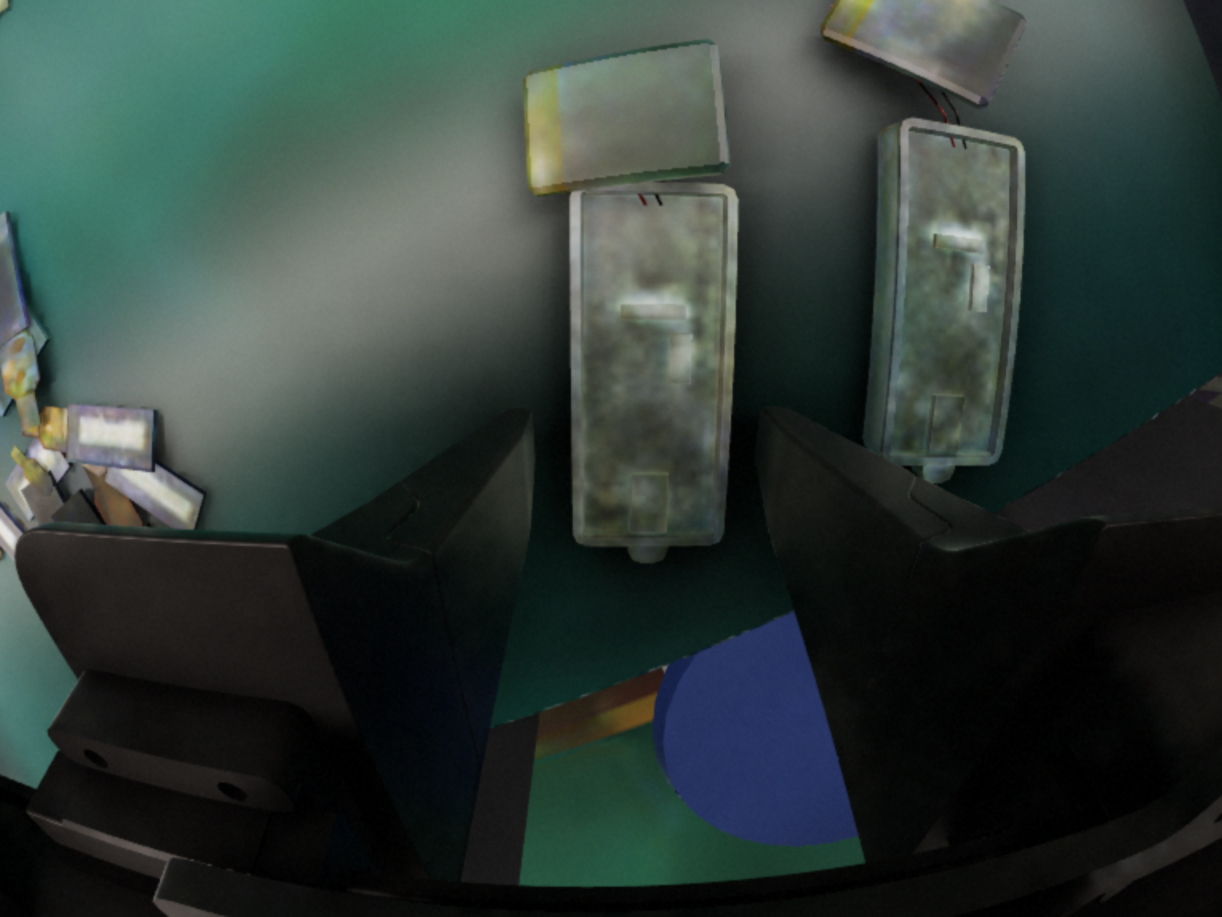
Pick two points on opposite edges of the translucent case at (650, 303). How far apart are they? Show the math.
Real size ≈ 2.6 cm
Opposite edges: (571, 313), (735, 294)
Apparent size = sqrt((735 - 571)^2 + (313 - 294)^2) = 165 px
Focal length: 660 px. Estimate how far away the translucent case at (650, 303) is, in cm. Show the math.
Distance from the camera = focal length * real size / apparent size = 660 * 2.6 / 165 = 10.4 cm
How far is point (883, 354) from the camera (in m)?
0.105
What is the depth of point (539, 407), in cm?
11.4
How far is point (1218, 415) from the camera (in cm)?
30.7
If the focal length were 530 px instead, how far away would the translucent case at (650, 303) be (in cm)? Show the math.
Distance from the camera = focal length * real size / apparent size = 530 * 2.6 / 165 = 8.4 cm
